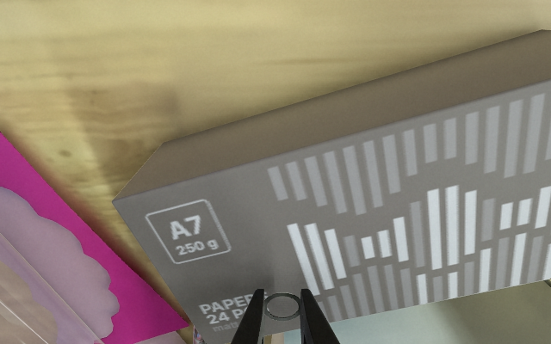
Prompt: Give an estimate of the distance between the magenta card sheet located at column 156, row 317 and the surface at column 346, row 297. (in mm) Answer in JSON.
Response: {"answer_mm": 158}

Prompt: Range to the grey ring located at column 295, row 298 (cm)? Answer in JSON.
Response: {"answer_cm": 11.2}

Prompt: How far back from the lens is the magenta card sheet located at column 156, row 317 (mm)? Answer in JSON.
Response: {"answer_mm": 219}

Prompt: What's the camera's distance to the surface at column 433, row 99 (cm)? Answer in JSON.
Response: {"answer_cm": 10.1}

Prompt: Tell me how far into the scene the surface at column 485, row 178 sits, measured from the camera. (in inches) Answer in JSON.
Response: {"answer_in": 4.1}

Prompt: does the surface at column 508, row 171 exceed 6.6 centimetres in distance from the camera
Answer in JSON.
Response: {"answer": true}

